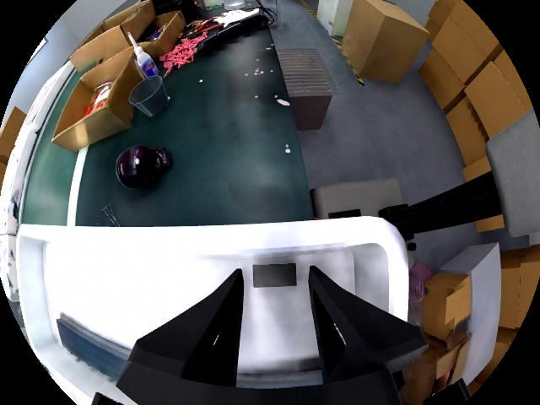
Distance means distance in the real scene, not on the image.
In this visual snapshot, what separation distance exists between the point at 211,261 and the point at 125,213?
0.201 metres

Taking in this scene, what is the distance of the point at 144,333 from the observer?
0.353 ft

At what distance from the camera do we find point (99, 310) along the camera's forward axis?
110mm

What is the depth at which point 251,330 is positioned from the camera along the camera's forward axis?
111 mm

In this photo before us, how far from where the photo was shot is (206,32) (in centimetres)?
32.2

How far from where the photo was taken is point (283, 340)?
109mm

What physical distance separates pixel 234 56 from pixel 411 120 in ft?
4.919

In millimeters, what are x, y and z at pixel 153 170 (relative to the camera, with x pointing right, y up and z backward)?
(-149, 42, -215)

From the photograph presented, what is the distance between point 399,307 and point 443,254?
1.413 metres

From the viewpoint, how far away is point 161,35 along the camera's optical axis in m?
0.266

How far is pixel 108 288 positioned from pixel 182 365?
0.498 ft

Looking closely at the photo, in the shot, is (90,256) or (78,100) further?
(78,100)

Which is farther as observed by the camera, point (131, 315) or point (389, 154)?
point (389, 154)

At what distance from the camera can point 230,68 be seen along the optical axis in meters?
0.286

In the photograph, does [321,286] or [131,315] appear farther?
[131,315]

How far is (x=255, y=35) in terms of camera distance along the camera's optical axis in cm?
31.9

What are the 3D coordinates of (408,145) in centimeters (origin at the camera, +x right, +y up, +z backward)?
(98.6, 40.5, -108.2)
